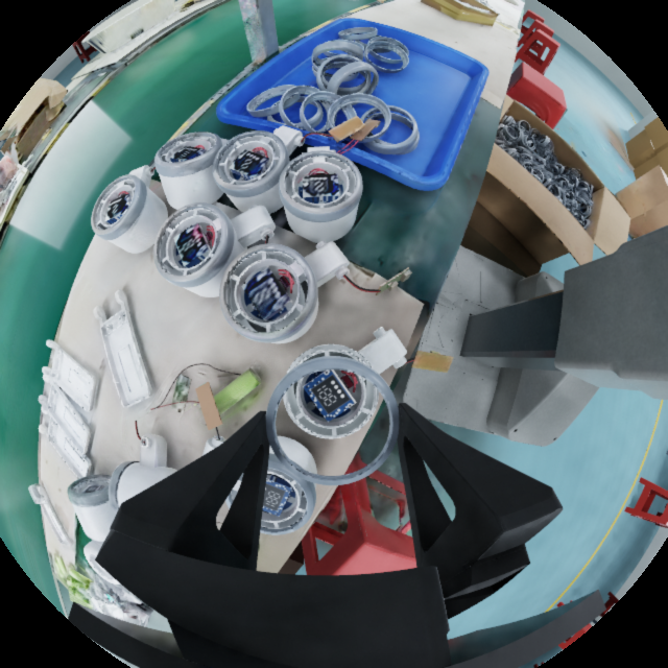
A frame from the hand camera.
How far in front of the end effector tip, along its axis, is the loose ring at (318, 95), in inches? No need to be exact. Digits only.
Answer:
7
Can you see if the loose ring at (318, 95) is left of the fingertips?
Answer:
yes
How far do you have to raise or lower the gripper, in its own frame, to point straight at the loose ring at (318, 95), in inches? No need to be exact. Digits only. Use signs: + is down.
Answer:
-8
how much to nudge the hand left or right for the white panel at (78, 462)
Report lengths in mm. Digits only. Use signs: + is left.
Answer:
288
